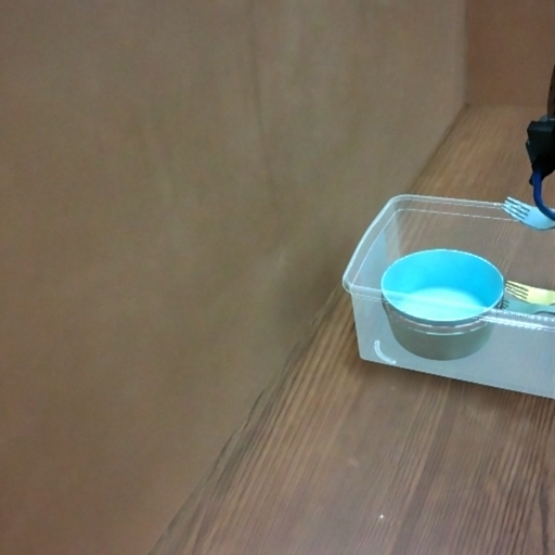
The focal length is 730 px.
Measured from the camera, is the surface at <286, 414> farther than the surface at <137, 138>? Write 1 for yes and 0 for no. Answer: 1
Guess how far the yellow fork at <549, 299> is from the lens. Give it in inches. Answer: about 30.2 inches
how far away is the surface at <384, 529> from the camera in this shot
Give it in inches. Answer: about 22.5 inches
